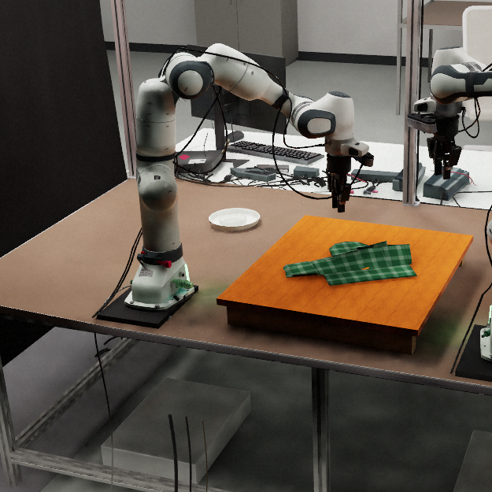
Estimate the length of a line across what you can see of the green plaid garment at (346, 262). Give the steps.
Actual size ≈ 38.6 cm
Opposite edges: (283, 269), (410, 255)
Size in pixels = sqrt((410 - 283)^2 + (269 - 255)^2) = 128 px
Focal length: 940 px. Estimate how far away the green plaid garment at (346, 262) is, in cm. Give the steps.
Distance from the camera = focal length * actual size / size in pixels = 940 * 38.6 / 128 = 283.5 cm
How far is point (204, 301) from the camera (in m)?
2.818
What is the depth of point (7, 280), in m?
2.976
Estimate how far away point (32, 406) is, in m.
3.627
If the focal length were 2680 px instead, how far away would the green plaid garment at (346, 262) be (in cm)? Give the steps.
Distance from the camera = focal length * actual size / size in pixels = 2680 * 38.6 / 128 = 808.2 cm
